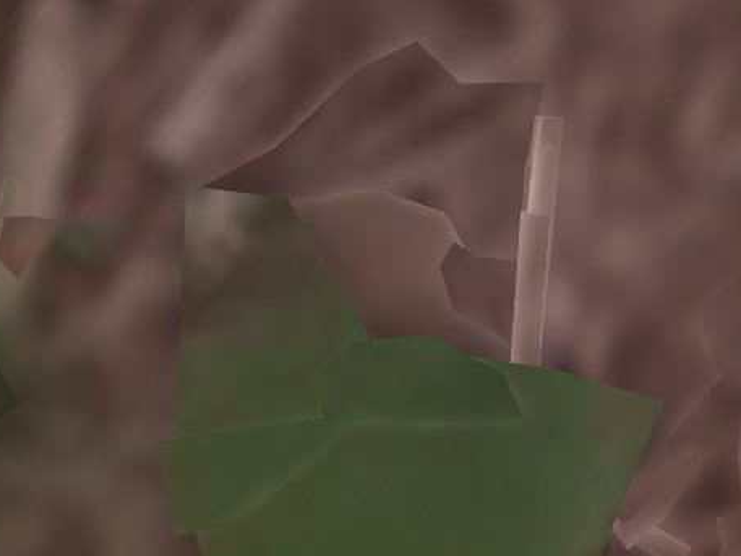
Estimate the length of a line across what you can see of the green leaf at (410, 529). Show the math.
Actual span ≈ 4.5 cm
Endpoints: (167, 500), (601, 553)
Apparent span = √((601 − 167)² + (553 − 500)²) = 437 px
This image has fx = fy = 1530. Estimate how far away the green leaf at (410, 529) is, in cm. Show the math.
Distance from the camera = focal length × actual span / apparent span = 1530 × 4.5 / 437 = 15.8 cm
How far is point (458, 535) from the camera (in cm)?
15.7
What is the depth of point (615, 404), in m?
0.171
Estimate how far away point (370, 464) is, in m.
0.158
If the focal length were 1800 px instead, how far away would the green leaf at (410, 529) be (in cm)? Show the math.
Distance from the camera = focal length × actual span / apparent span = 1800 × 4.5 / 437 = 18.5 cm
